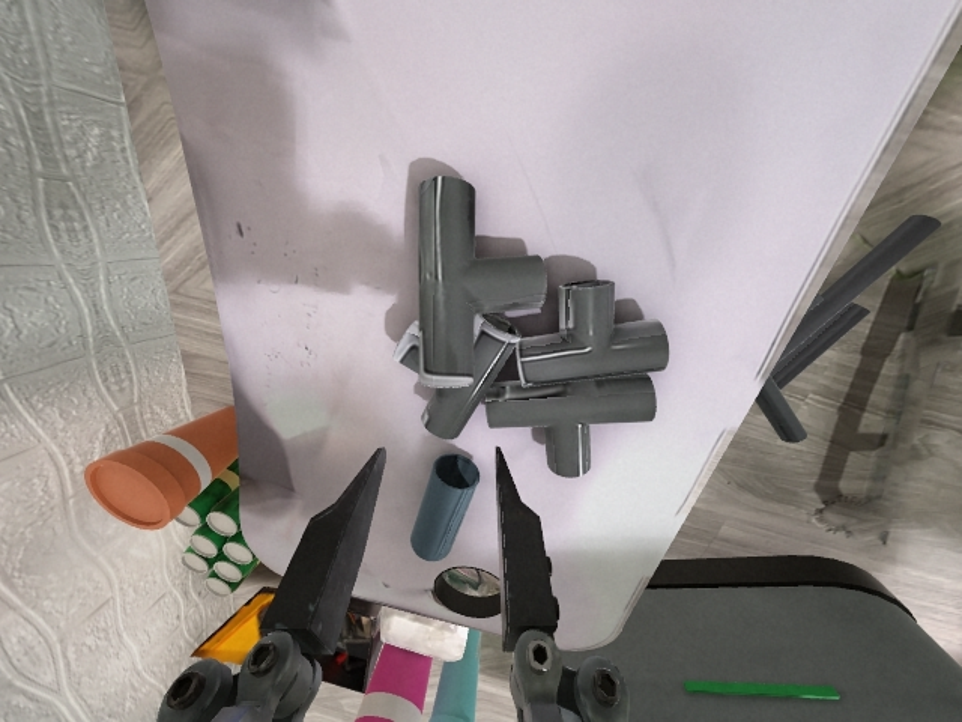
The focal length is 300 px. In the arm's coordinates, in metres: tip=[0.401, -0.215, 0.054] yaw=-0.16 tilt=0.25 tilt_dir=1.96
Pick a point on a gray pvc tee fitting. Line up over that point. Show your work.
Gray pvc tee fitting: pixel (568, 405)
Spot straight below the gripper: (468, 380)
Error right in the image ≈ 0.062 m
Error up in the image ≈ -0.013 m
Image right, in the arm's axes = (cos(yaw), sin(yaw)) = (cos(-0.16), sin(-0.16)) = (0.987, -0.159)
Image up, in the arm's axes = (-sin(yaw), cos(yaw)) = (0.159, 0.987)
Move = error right × image right + error up × image up = 0.062 × (0.987, -0.159) + (-0.013) × (0.159, 0.987) = (0.059, -0.023) m
New position = tip + move = (0.401, -0.215) + (0.059, -0.023) = (0.460, -0.238) m
Distance to move = √(0.059² + (-0.023)²) = 0.063 m
Lined up before moving (within 0.02 m)? 0.063 ≥ 0.02, so no
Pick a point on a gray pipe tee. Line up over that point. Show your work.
Gray pipe tee: pixel (576, 340)
Spot straight below the gripper: (468, 380)
Error right in the image ≈ 0.062 m
Error up in the image ≈ 0.027 m
Image right, in the arm's axes = (cos(yaw), sin(yaw)) = (cos(-0.16), sin(-0.16)) = (0.987, -0.159)
Image up, in the arm's axes = (-sin(yaw), cos(yaw)) = (0.159, 0.987)
Move = error right × image right + error up × image up = 0.062 × (0.987, -0.159) + 0.027 × (0.159, 0.987) = (0.065, 0.017) m
New position = tip + move = (0.401, -0.215) + (0.065, 0.017) = (0.466, -0.198) m
Distance to move = √(0.065² + 0.017²) = 0.067 m
Lined up before moving (within 0.02 m)? 0.067 ≥ 0.02, so no
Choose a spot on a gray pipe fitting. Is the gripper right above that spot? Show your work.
Gray pipe fitting: pixel (462, 289)
Spot straight below the gripper: (468, 380)
Error right in the image ≈ 0.000 m
Error up in the image ≈ 0.057 m
Image right, in the arm's axes = (cos(yaw), sin(yaw)) = (cos(-0.16), sin(-0.16)) = (0.987, -0.159)
Image up, in the arm's axes = (-sin(yaw), cos(yaw)) = (0.159, 0.987)
Move = error right × image right + error up × image up = 0.000 × (0.987, -0.159) + 0.057 × (0.159, 0.987) = (0.009, 0.056) m
New position = tip + move = (0.401, -0.215) + (0.009, 0.056) = (0.410, -0.159) m
Distance to move = √(0.009² + 0.056²) = 0.057 m
Lined up (within 0.02 m)? 0.057 ≥ 0.02, so no
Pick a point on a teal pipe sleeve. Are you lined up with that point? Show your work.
Teal pipe sleeve: pixel (439, 531)
Spot straight below the gripper: (468, 380)
Error right in the image ≈ -0.023 m
Error up in the image ≈ -0.125 m
Image right, in the arm's axes = (cos(yaw), sin(yaw)) = (cos(-0.16), sin(-0.16)) = (0.987, -0.159)
Image up, in the arm's axes = (-sin(yaw), cos(yaw)) = (0.159, 0.987)
Move = error right × image right + error up × image up = -0.023 × (0.987, -0.159) + (-0.125) × (0.159, 0.987) = (-0.043, -0.120) m
New position = tip + move = (0.401, -0.215) + (-0.043, -0.120) = (0.358, -0.335) m
Distance to move = √((-0.043)² + (-0.120)²) = 0.127 m
Lined up (within 0.02 m)? 0.127 ≥ 0.02, so no
